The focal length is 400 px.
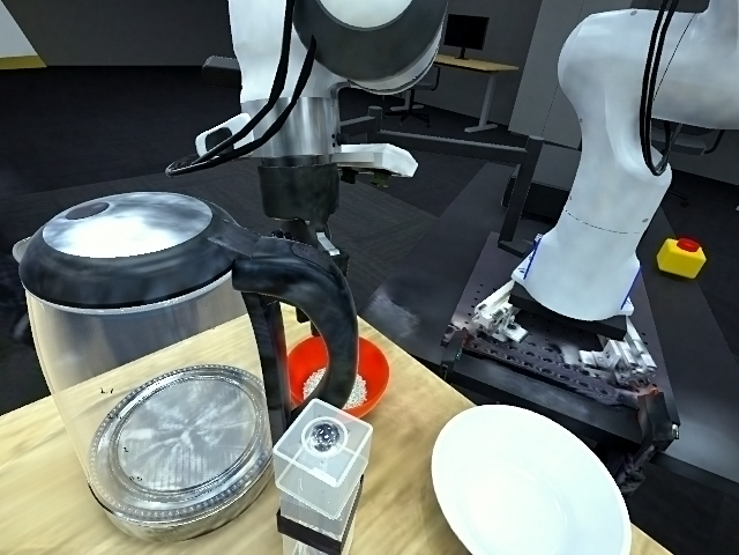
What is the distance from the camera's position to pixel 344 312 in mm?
269

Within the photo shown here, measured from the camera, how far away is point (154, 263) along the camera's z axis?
0.212 m

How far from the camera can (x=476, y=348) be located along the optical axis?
2.059 ft

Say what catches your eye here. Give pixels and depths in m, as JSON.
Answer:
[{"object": "clear grinder", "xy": [336, 459], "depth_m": 0.220}, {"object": "glass kettle", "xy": [199, 377], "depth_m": 0.242}]

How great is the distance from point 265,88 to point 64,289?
213 millimetres

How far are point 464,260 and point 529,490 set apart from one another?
57.4 cm

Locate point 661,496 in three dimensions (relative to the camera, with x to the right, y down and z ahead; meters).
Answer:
(0.854, 0.641, 1.168)

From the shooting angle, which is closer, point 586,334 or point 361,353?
point 361,353

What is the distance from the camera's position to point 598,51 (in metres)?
0.472

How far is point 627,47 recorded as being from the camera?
455 mm

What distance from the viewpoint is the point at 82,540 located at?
1.018 ft

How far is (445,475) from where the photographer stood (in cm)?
34.4

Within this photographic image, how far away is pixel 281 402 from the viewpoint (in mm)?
314

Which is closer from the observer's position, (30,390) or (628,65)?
(628,65)

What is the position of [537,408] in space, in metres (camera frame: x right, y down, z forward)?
(0.240, 0.187, 0.569)

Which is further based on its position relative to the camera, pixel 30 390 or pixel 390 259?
pixel 390 259

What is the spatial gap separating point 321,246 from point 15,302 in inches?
74.53

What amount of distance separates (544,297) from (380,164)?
38.9cm
